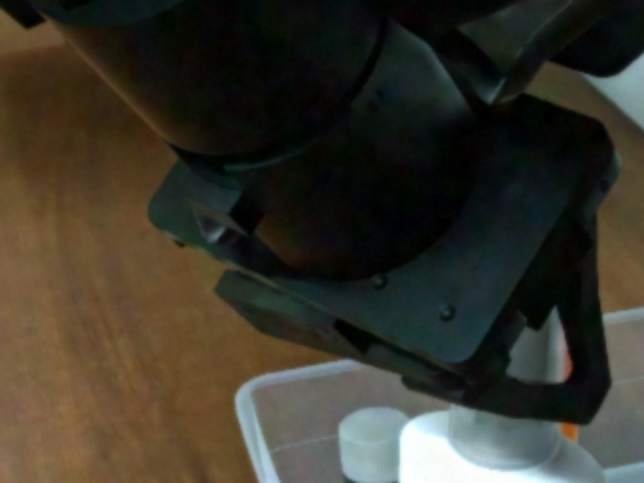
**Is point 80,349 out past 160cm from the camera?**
Nope

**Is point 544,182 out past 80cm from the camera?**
Nope

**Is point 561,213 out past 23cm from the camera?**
Yep

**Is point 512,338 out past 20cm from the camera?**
Yep

